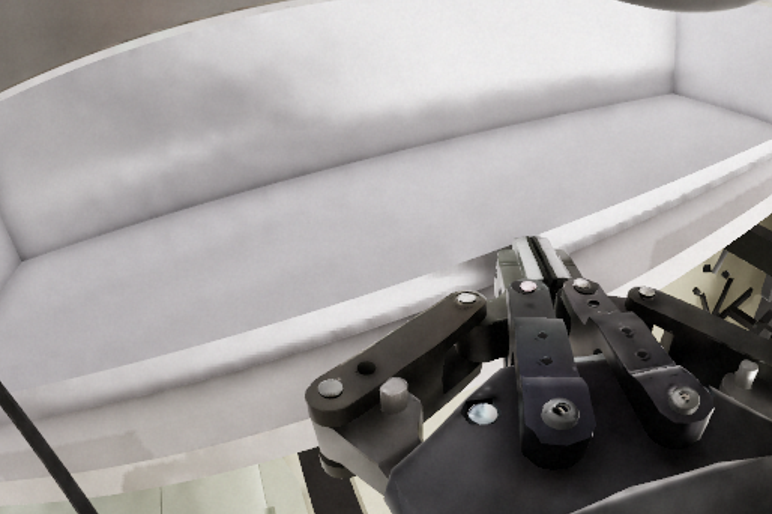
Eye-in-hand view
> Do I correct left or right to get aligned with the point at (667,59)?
Right
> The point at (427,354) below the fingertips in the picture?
Yes
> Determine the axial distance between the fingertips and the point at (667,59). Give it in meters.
0.234 m
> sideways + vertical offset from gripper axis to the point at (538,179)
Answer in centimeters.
Right: 1.5 cm, up: 1.5 cm
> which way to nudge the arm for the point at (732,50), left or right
Right
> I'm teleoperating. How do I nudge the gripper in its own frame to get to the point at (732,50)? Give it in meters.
Right: 0.217 m, up: 0.105 m, forward: 0.179 m
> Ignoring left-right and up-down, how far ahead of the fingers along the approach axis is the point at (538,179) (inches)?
2.4 in
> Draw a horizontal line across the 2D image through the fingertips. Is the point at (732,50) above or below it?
Above
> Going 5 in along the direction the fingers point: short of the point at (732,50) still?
Yes
